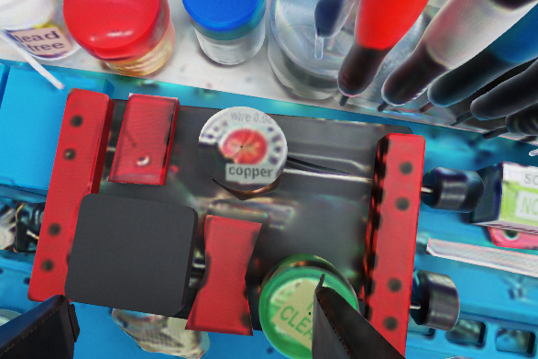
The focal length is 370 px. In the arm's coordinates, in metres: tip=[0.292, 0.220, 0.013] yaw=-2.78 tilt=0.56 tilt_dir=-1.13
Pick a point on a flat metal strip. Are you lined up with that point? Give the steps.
Flat metal strip: pixel (532, 268)
Spot straight below the gripper: (218, 282)
Error right in the picture ≈ 0.118 m
Error up in the picture ≈ 0.004 m
Picture right, in the arm's axes = (cos(yaw), sin(yaw)) = (cos(-2.78), sin(-2.78)) = (-0.935, -0.354)
Picture up, in the arm's axes = (-sin(yaw), cos(yaw)) = (0.354, -0.935)
Move = error right × picture right + error up × picture up = 0.118 × (-0.935, -0.354) + 0.004 × (0.354, -0.935) = (-0.109, -0.046) m
Goal = tip + move = (0.292, 0.220) + (-0.109, -0.046) = (0.183, 0.174) m
Distance to move = √((-0.109)² + (-0.046)²) = 0.118 m
Lined up (within 0.02 m)? 0.118 ≥ 0.02, so no
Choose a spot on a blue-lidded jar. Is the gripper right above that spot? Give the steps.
Blue-lidded jar: pixel (231, 51)
Spot straight below the gripper: (218, 282)
Error right in the picture ≈ 0.004 m
Error up in the picture ≈ 0.088 m
Picture right, in the arm's axes = (cos(yaw), sin(yaw)) = (cos(-2.78), sin(-2.78)) = (-0.935, -0.354)
Picture up, in the arm's axes = (-sin(yaw), cos(yaw)) = (0.354, -0.935)
Move = error right × picture right + error up × picture up = 0.004 × (-0.935, -0.354) + 0.088 × (0.354, -0.935) = (0.027, -0.084) m
Goal = tip + move = (0.292, 0.220) + (0.027, -0.084) = (0.319, 0.136) m
Distance to move = √(0.027² + (-0.084)²) = 0.088 m
Lined up (within 0.02 m)? 0.088 ≥ 0.02, so no
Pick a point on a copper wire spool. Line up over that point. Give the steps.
Copper wire spool: pixel (232, 141)
Spot straight below the gripper: (218, 282)
Error right in the picture ≈ 0.007 m
Error up in the picture ≈ 0.046 m
Picture right, in the arm's axes = (cos(yaw), sin(yaw)) = (cos(-2.78), sin(-2.78)) = (-0.935, -0.354)
Picture up, in the arm's axes = (-sin(yaw), cos(yaw)) = (0.354, -0.935)
Move = error right × picture right + error up × picture up = 0.007 × (-0.935, -0.354) + 0.046 × (0.354, -0.935) = (0.010, -0.045) m
Goal = tip + move = (0.292, 0.220) + (0.010, -0.045) = (0.302, 0.175) m
Distance to move = √(0.010² + (-0.045)²) = 0.046 m
Lined up before the move (within 0.02 m)? 0.046 ≥ 0.02, so no
